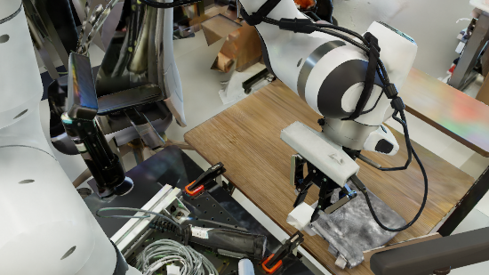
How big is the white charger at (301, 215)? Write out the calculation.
True size ≈ 5.3 cm
Edges: (292, 225), (311, 206)
Apparent size = √((311 - 292)² + (225 - 206)²) = 27 px
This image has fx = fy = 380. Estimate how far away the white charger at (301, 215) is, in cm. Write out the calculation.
Distance from the camera = focal length · true size / apparent size = 380 · 5.3 / 27 = 74.6 cm
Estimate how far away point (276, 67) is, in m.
0.55
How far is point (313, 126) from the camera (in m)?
1.04
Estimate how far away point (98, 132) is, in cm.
77.1
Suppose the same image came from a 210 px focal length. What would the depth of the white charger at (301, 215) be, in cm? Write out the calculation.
Distance from the camera = focal length · true size / apparent size = 210 · 5.3 / 27 = 41.2 cm
